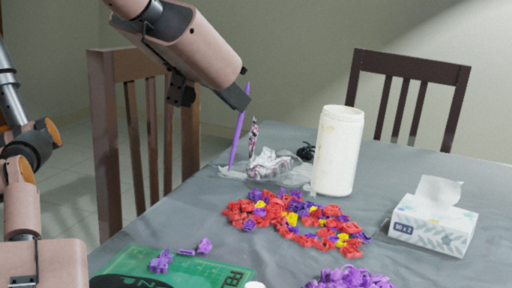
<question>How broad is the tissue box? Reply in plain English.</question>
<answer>The tissue box: about 15.4 cm.</answer>
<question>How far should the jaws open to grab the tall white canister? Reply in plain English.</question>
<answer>Probably around 9.7 cm.</answer>
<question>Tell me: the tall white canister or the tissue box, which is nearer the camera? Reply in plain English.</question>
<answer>Pretty sure it's the tissue box.</answer>
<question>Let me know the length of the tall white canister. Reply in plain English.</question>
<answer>About 21.3 cm.</answer>
